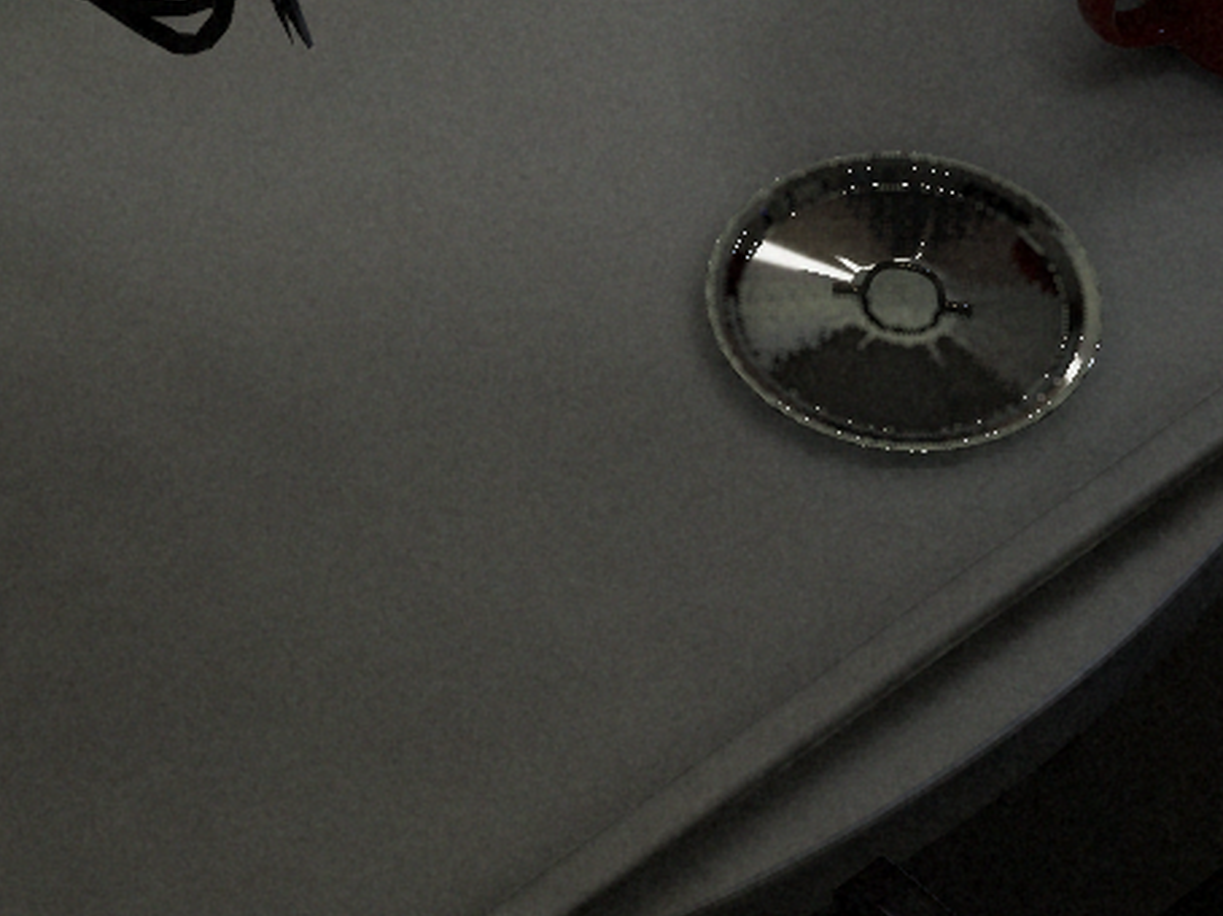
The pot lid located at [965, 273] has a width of 0.1m.
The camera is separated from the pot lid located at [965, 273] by 2.2m.
